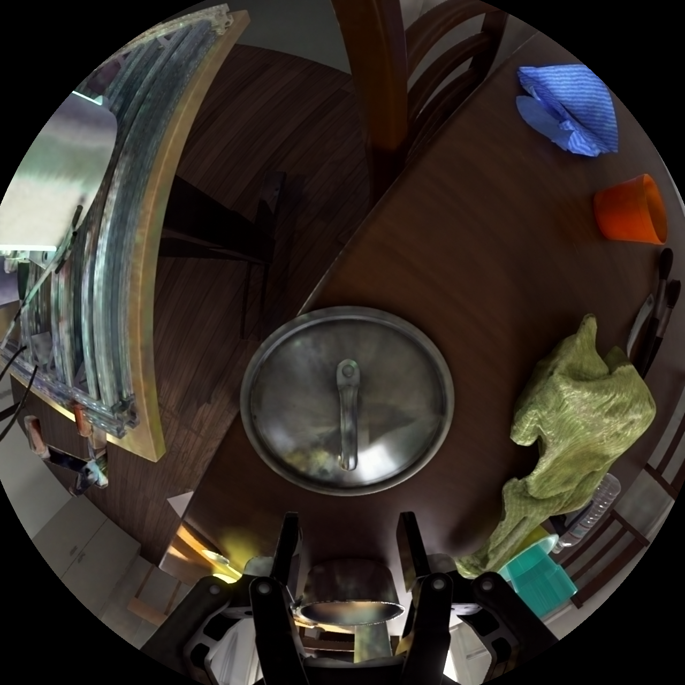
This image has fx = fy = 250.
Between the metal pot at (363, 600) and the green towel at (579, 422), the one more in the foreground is the green towel.
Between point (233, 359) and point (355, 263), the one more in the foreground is point (355, 263).
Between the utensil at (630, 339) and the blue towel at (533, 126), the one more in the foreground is the blue towel.
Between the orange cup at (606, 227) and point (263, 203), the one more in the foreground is the orange cup at (606, 227).
